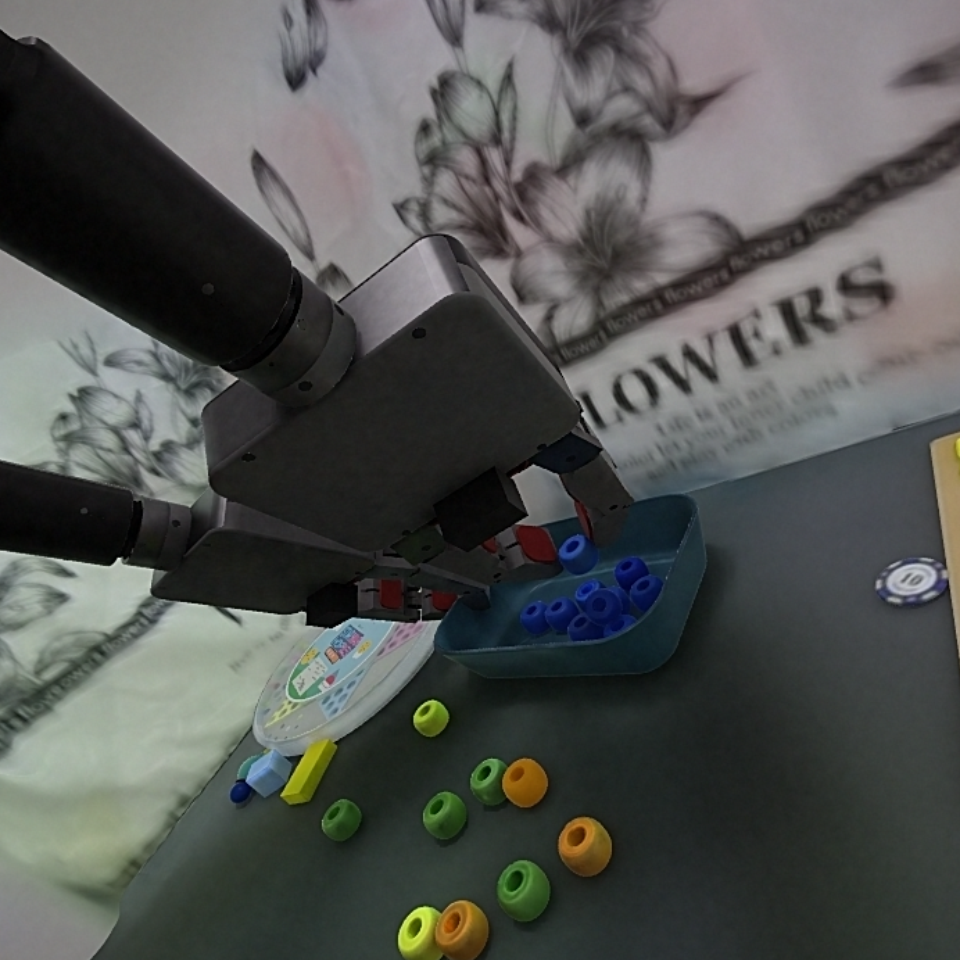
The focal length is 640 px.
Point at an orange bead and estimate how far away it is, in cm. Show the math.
Location: (462, 935)
Endpoints: (439, 917), (484, 946)
Size in pixels = √((484 − 439)² + (946 − 917)²) = 54 px
Real size ≈ 2.9 cm
Distance = focal length × real size / size in pixels = 640 × 2.9 / 54 = 34.4 cm
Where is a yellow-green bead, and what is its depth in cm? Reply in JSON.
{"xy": [423, 927], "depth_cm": 36.6}
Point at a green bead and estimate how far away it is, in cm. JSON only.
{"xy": [529, 884], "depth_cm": 34.9}
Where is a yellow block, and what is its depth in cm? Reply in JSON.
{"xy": [304, 784], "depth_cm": 57.5}
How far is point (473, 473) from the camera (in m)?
0.329
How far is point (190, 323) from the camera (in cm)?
20.1
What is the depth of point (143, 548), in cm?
40.7
